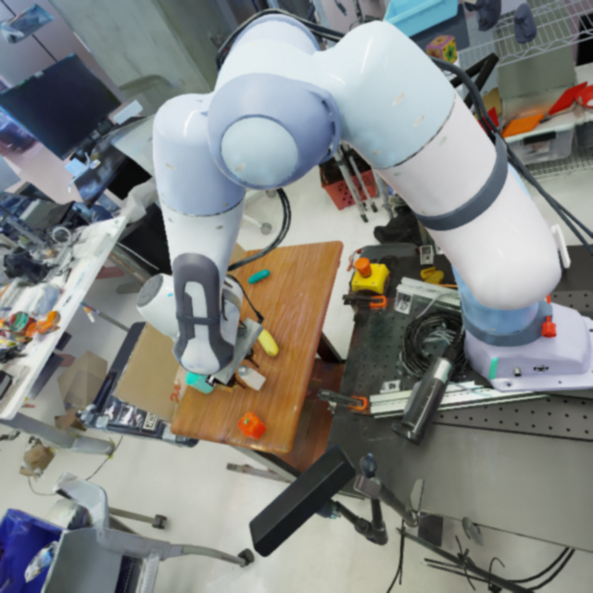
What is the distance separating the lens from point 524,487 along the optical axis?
2.188ft

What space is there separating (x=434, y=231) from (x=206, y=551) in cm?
127.1

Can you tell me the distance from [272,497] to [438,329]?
43.01 inches

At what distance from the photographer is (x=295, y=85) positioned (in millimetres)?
333

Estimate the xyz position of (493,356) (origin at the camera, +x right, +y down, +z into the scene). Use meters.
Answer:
(0.334, 0.101, 0.674)

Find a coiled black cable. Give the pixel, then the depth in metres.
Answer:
[447, 321], 0.842 metres

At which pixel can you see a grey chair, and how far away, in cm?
(76, 567), 95.3 cm

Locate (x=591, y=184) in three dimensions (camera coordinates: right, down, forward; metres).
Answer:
(1.323, -0.501, 1.782)

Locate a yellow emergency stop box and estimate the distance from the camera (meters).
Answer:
[368, 284], 0.988 meters

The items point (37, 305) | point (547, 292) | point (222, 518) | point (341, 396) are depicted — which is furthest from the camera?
point (37, 305)

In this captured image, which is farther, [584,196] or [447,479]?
[584,196]

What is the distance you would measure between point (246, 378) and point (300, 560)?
89.5 centimetres

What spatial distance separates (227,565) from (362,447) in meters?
1.056

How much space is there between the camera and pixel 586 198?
175.1 centimetres

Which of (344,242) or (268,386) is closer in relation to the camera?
(268,386)

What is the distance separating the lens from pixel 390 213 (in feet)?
6.980

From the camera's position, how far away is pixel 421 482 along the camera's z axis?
72.7cm

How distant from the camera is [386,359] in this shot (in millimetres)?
898

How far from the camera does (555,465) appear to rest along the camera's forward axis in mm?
667

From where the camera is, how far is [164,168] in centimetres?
44.0
